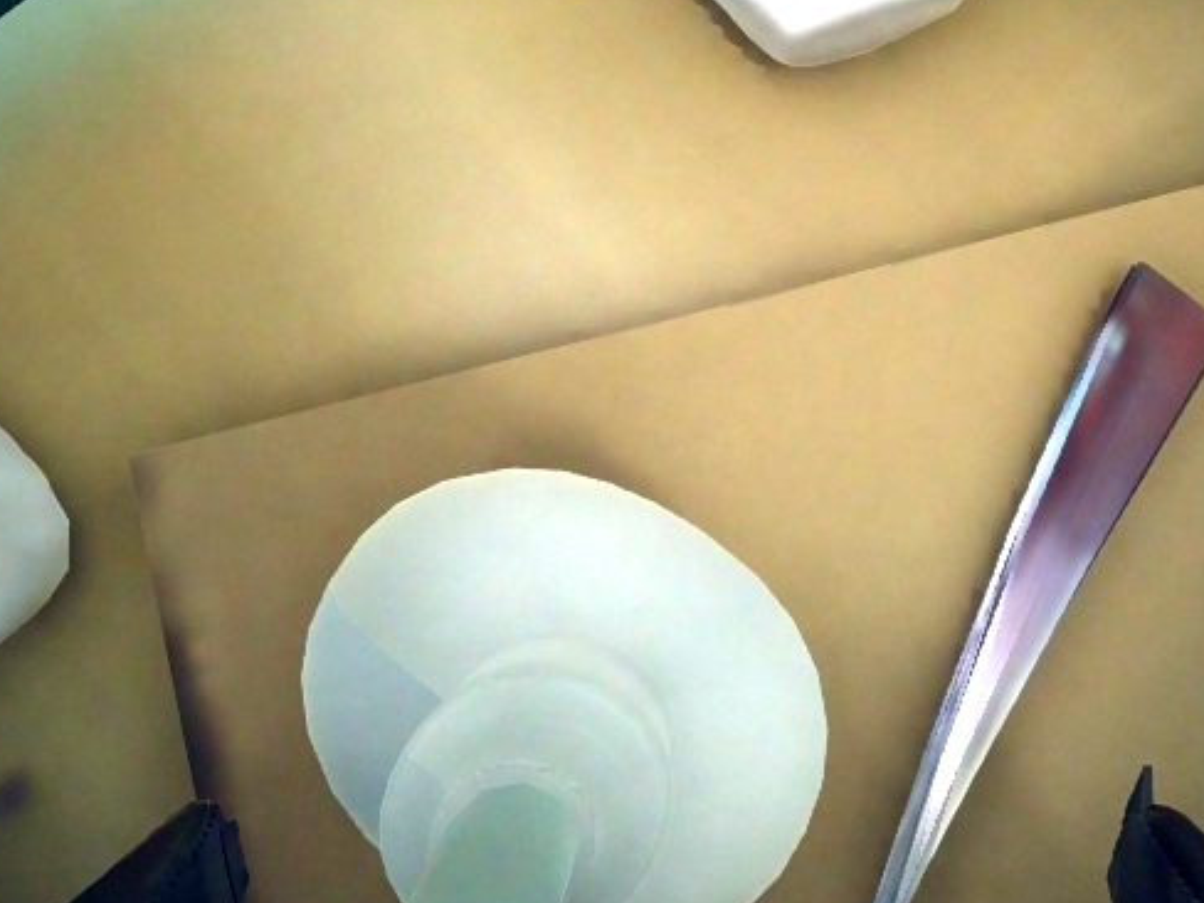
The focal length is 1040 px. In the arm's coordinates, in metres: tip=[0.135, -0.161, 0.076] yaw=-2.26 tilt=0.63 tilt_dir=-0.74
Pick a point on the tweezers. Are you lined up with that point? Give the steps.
Tweezers: at (1042, 556)
Where the gripper would land if lowered straight down: (676, 753)
Offset right in the image ≈ 0.044 m
Offset up in the image ≈ 0.026 m
Image right, in the arm's axes = (cos(yaw), sin(yaw)) = (cos(-2.26), sin(-2.26)) = (-0.636, -0.772)
Image up, in the arm's axes = (-sin(yaw), cos(yaw)) = (0.772, -0.636)
Move = offset right × image right + offset up × image up = 0.044 × (-0.636, -0.772) + 0.026 × (0.772, -0.636) = (-0.008, -0.051) m
Goal = tip + move = (0.135, -0.161) + (-0.008, -0.051) = (0.127, -0.212) m
Distance to move = √((-0.008)² + (-0.051)²) = 0.052 m
Lined up (within 0.02 m)? 0.052 ≥ 0.02, so no
